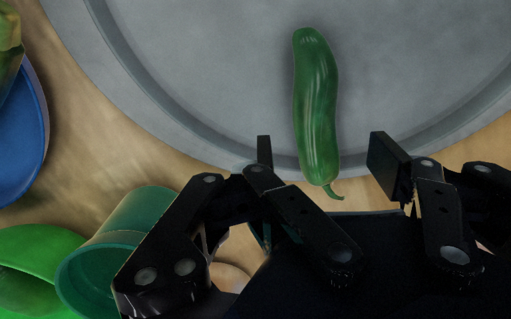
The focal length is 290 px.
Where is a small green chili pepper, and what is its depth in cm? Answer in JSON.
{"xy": [313, 78], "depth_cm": 17.7}
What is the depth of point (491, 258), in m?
0.077
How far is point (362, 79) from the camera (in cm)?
20.5
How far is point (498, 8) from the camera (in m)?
0.187
